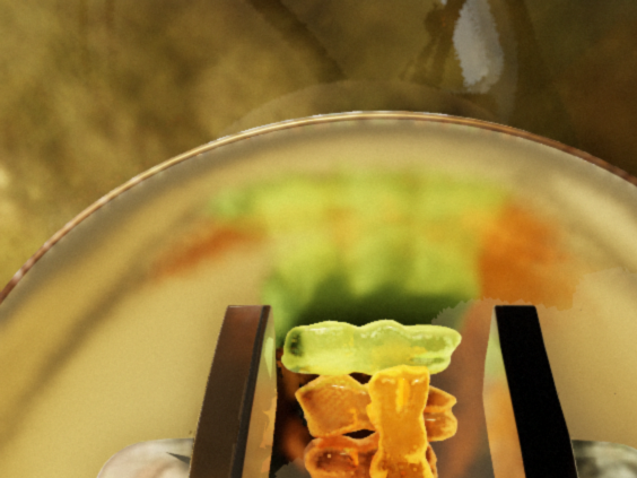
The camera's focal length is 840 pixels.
[request] Along the approach direction, how far must the gripper still advance to reach the green gummy sweet located at (304, 344)? Use centimeters. Number only.
[reply] 1.0
[request] I need to center on the green gummy sweet located at (304, 344). Shift left or right?
[reply] left
[request] Tell me whether the jaws would still fall short of the surface at (478, 251) once pushed 3.8 cm along their axis. Write 1 for yes and 0 for no.
[reply] 0
[request] The surface at (290, 324) within 1 cm of the fingers' ends? Write 1 for yes and 0 for no.
[reply] 0
[request] Which way to the surface at (502, 244) from the tool tip, left or right?
[reply] right
[request] Which direction and how far sideways to align the fingertips with the surface at (478, 251)? Use centimeters. Number only. Positive means right.
[reply] +1.8
